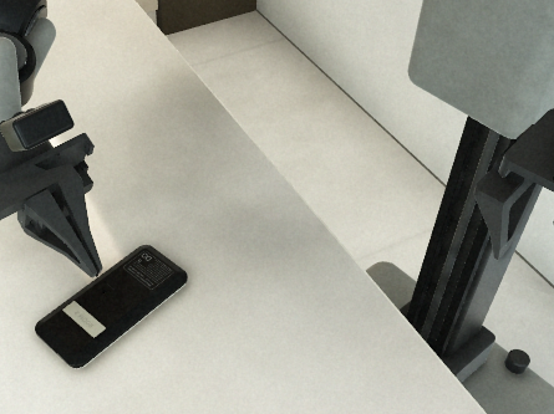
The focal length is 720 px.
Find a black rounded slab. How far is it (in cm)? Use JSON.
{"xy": [101, 316], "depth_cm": 59.0}
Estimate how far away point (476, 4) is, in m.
0.761
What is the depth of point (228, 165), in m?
0.734
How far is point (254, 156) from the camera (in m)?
0.744
